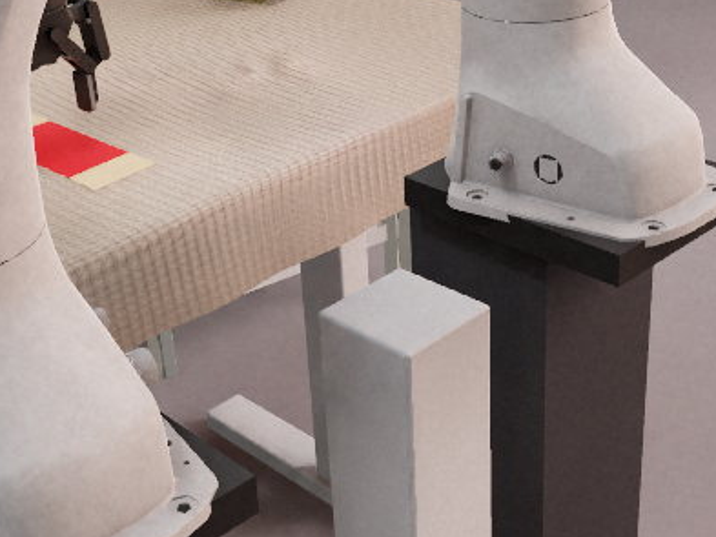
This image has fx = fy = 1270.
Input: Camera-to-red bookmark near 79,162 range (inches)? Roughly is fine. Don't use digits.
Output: forty-five inches
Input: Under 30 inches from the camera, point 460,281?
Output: no
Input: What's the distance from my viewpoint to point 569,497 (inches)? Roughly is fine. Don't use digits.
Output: forty-four inches
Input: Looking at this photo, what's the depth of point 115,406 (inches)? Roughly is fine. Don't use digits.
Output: twenty-six inches
